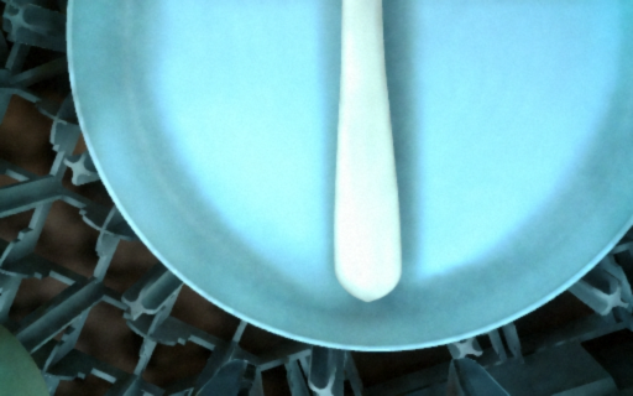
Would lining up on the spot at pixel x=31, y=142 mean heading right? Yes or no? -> no
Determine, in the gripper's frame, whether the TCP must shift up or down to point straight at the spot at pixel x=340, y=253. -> To aim directly at the spot at pixel x=340, y=253, the end effector must shift, in its own frame, down.
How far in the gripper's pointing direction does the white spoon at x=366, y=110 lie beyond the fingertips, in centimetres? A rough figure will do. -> 11 centimetres ahead.
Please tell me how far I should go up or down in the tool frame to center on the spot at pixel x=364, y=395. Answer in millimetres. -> It's 161 millimetres down in the gripper's frame.
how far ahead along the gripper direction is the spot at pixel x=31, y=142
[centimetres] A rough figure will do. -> Approximately 21 centimetres.
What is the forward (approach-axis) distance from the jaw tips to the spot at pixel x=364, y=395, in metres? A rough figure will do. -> Approx. 0.16 metres.
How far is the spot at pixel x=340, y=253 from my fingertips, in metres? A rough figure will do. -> About 0.11 metres.
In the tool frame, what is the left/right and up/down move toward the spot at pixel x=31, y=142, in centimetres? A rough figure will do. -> Move the gripper 15 centimetres to the left and 5 centimetres down.
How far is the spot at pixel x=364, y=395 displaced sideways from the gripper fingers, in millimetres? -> 14 millimetres to the right or so.
